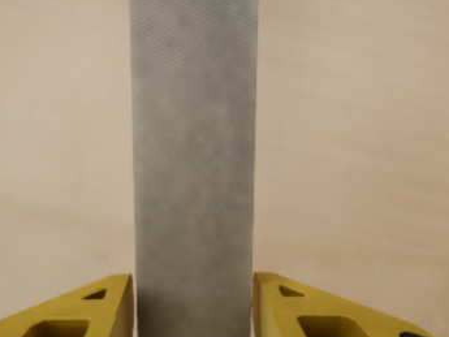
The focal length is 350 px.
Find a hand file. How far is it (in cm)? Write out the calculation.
Location: (188, 193)
Opposite edges: (131, 119), (255, 119)
Size in pixels = 255 - 131 = 124 px
Actual size: about 2.6 cm
Distance from the camera = focal length * actual size / size in pixels = 350 * 2.6 / 124 = 7.3 cm
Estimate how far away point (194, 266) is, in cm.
7.9
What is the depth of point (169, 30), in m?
0.072
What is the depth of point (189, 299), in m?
0.080
